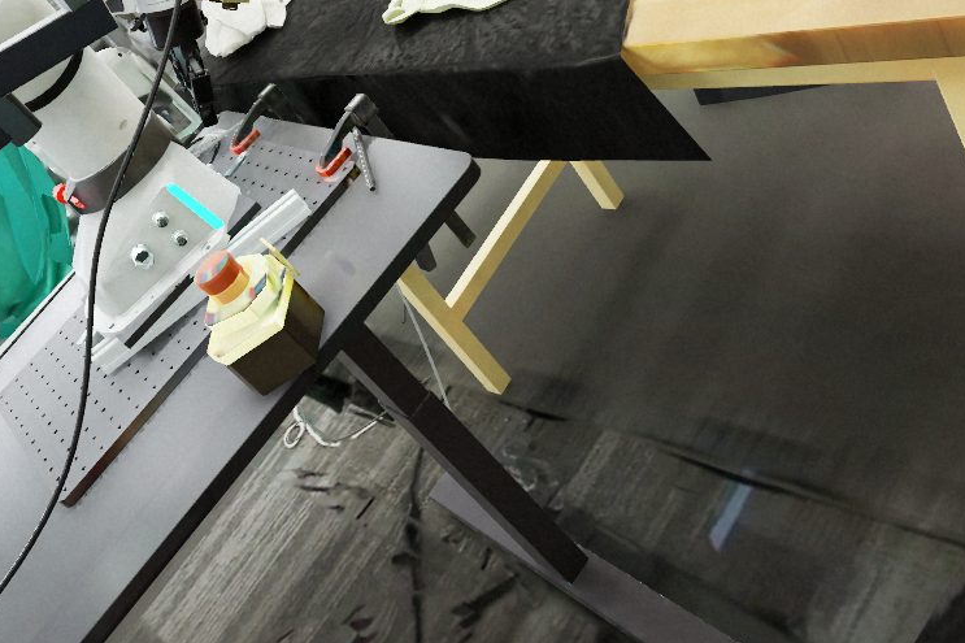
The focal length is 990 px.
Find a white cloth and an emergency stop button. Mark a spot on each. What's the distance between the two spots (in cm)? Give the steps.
White cloth: at (261, 12), depth ≈ 146.8 cm
Emergency stop button: at (239, 311), depth ≈ 86.0 cm
Gap across the image ≈ 36.3 cm
Depth gap = 146.8 - 86.0 = 60.8 cm
Total distance = √(gap across the image² + depth gap²) = √(36.3² + 60.8²) = 70.8 cm
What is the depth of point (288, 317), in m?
0.870
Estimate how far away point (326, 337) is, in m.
0.900
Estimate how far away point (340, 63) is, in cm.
123.5
